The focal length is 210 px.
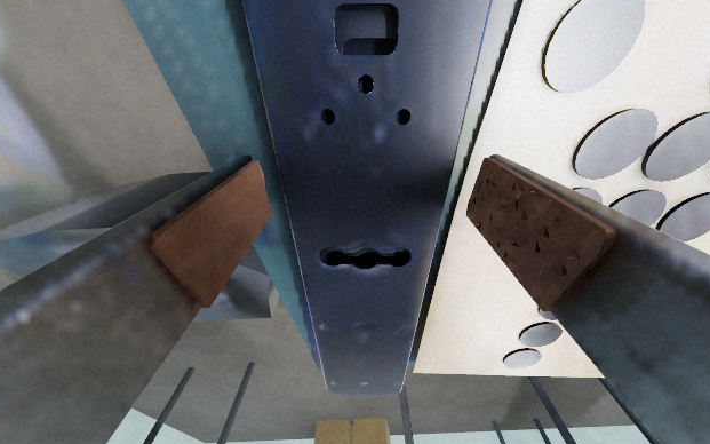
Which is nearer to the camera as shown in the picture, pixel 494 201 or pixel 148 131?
pixel 494 201

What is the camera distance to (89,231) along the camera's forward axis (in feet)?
1.779

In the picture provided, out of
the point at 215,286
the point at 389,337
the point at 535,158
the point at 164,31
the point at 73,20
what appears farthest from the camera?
the point at 73,20

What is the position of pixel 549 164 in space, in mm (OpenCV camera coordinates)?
(95, -28, 102)

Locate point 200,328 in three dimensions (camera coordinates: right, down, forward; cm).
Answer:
(-110.9, 76.6, 154.0)

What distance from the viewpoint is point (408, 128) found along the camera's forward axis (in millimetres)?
79

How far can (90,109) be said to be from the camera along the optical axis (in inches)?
30.18

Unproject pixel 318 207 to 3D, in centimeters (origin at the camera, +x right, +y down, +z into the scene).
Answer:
(-1.7, -0.7, 9.8)

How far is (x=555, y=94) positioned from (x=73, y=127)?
1.383 meters

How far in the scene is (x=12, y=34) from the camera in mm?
656

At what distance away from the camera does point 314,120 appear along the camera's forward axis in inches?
3.07

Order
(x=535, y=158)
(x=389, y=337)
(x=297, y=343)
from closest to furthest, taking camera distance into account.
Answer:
(x=535, y=158), (x=389, y=337), (x=297, y=343)

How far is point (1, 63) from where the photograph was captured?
0.697 metres

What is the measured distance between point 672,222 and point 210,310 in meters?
0.935

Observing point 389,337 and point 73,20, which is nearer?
point 389,337

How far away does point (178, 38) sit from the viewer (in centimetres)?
8.1

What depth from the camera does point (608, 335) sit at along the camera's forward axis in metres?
0.041

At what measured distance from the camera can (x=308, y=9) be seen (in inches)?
2.43

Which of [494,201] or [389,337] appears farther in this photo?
[389,337]

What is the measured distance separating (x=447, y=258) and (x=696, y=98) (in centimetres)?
12.1

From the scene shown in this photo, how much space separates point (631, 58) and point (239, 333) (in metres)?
1.969

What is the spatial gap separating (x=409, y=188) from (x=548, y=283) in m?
0.055

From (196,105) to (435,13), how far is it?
0.328ft
